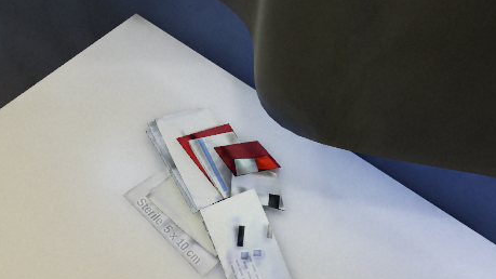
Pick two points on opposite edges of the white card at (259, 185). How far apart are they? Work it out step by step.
Physical span ≈ 4.7 cm
Edge pixels: (231, 178), (280, 191)
Span in pixels = √((280 - 231)² + (191 - 178)²) = 51 px
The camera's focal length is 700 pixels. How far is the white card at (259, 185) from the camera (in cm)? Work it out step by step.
Depth = focal length × physical span / span in pixels = 700 × 4.7 / 51 = 64.5 cm
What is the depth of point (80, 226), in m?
0.60
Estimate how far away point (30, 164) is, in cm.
63.3
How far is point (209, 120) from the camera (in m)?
0.68
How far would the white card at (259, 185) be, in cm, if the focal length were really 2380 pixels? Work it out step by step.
Depth = focal length × physical span / span in pixels = 2380 × 4.7 / 51 = 219.3 cm
